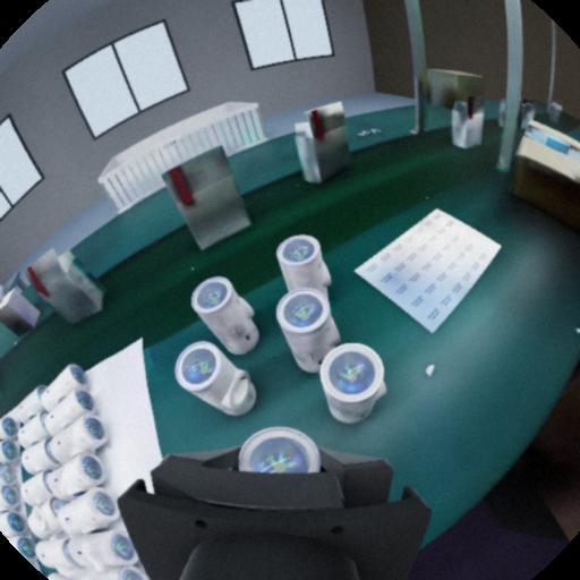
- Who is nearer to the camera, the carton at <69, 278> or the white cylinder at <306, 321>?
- The white cylinder is closest.
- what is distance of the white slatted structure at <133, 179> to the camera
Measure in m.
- It's roughly 0.706 metres from the lens.
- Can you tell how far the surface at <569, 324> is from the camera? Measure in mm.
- Depth: 220 millimetres.
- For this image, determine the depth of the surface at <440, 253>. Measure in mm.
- Roughly 353 millimetres from the viewpoint.
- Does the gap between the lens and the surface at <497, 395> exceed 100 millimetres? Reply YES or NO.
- YES
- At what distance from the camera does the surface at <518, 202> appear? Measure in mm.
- Maybe 398 millimetres.
